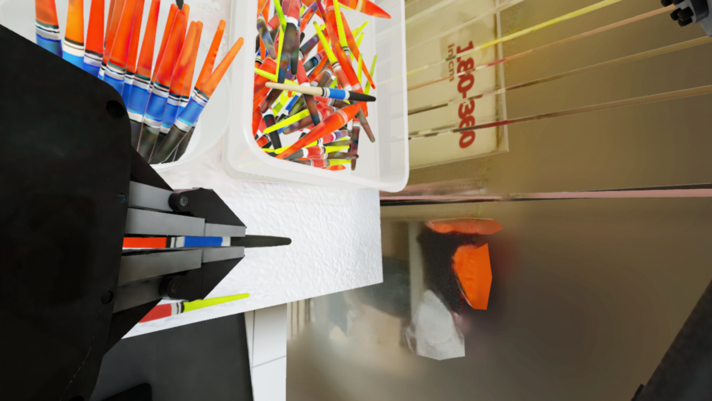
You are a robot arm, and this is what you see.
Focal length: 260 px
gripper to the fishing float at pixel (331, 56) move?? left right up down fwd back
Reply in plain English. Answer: Expressed in the hand's own frame, the displacement to the fishing float at pixel (331, 56) is 4.8 cm right, 18.5 cm up and 8.8 cm forward.
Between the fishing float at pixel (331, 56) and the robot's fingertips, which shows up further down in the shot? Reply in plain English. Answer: The robot's fingertips are further down in the shot.
